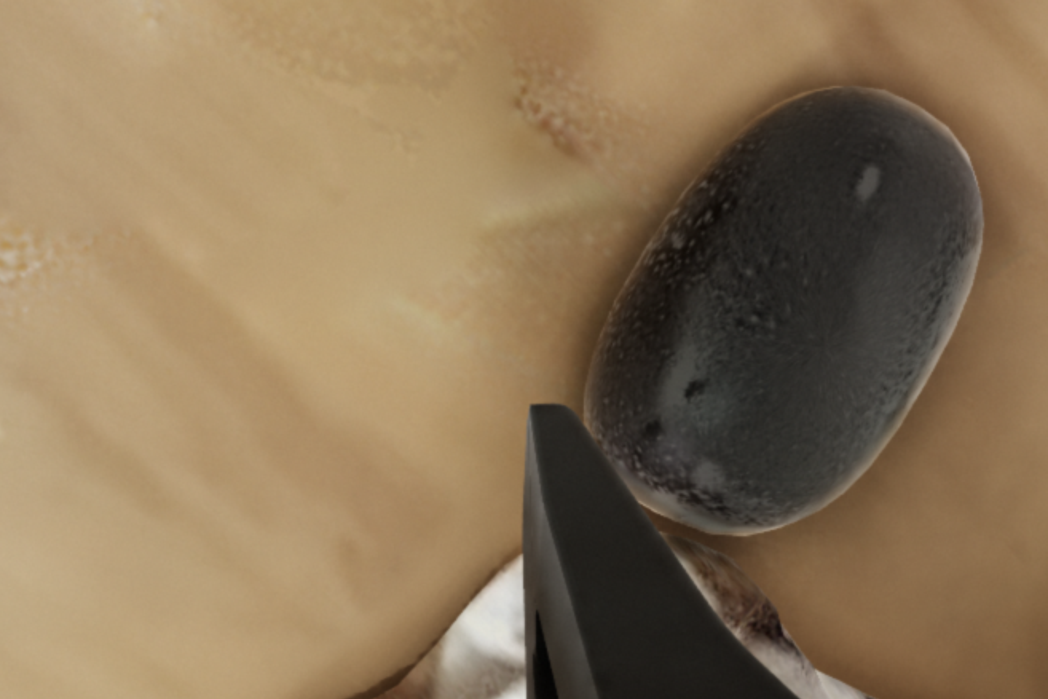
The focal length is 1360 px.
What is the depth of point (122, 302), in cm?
26.5
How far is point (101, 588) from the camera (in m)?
0.269
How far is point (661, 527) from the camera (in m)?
0.290
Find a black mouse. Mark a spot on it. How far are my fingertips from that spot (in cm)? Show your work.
Where the fingertips would meet: at (252, 462), depth ≈ 10.4 cm
Black mouse: at (820, 343), depth ≈ 25.1 cm
Forward = object depth - fingertip depth = 25.1 - 10.4 = 14.7 cm
Right of the fingertips ≈ 8.3 cm
Down from the fingertips ≈ -0.7 cm
Total distance = sqrt(forward^2 + right^2 + down^2) = sqrt(14.7^2 + 8.3^2 + (-0.7)^2) = 16.9 cm
